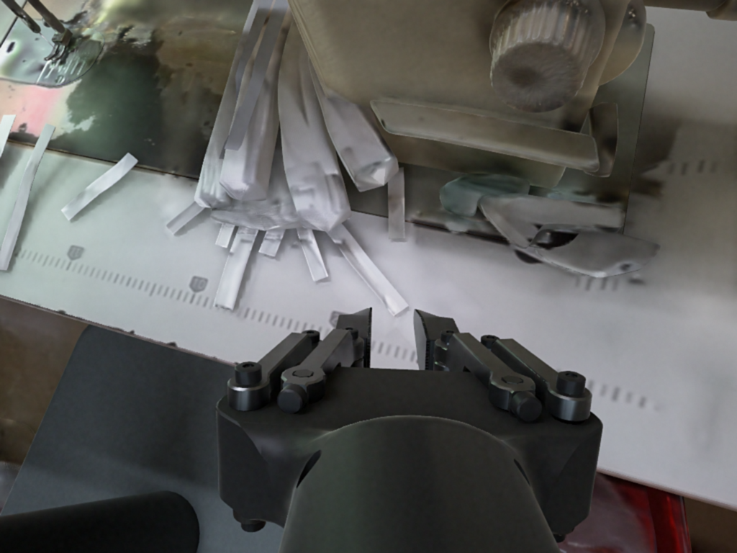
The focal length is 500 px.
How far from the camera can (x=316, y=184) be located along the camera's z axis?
0.302 metres

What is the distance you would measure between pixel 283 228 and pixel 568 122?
7.06 inches

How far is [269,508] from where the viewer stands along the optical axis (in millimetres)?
109

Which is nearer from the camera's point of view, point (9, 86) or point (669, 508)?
point (9, 86)

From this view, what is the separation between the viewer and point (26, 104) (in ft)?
1.349

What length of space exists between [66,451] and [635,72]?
927 millimetres

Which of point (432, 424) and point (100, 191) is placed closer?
point (432, 424)

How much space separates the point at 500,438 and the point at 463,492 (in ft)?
0.129

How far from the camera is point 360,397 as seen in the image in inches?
4.99

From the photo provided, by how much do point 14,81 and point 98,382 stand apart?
1.868ft

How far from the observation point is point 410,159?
33.3 cm

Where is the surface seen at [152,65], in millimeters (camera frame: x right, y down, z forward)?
(-173, -169, 403)

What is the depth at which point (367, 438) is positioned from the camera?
0.089 m

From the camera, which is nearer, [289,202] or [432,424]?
[432,424]

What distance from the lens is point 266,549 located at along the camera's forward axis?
726 millimetres

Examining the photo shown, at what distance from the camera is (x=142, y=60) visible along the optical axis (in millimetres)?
407

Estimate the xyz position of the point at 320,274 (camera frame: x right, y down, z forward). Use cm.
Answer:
(-3.1, -0.1, 32.2)
